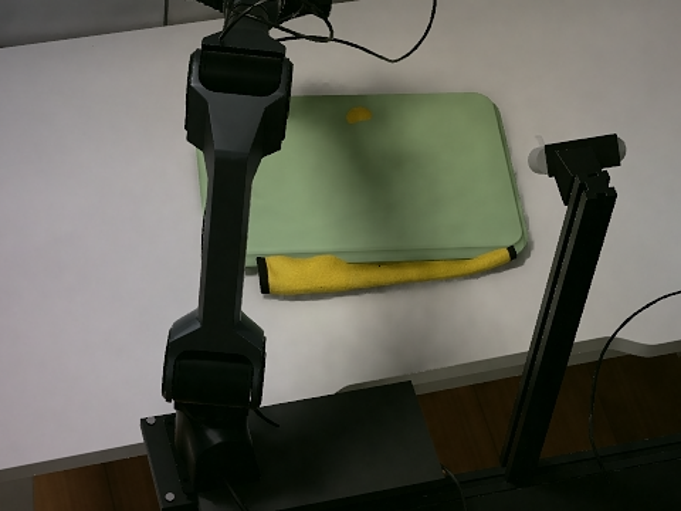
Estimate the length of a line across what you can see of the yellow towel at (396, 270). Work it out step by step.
Physical span ≈ 27.6 cm
Opposite edges: (258, 276), (497, 266)
Span in pixels = √((497 - 258)² + (276 - 266)²) = 239 px
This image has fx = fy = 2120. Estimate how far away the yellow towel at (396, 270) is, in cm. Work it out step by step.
Distance from the camera = focal length · physical span / span in pixels = 2120 · 27.6 / 239 = 244.8 cm
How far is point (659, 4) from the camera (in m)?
2.753
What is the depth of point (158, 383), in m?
2.283
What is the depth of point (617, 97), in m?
2.640
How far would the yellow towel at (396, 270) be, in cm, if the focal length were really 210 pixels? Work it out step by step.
Distance from the camera = focal length · physical span / span in pixels = 210 · 27.6 / 239 = 24.3 cm
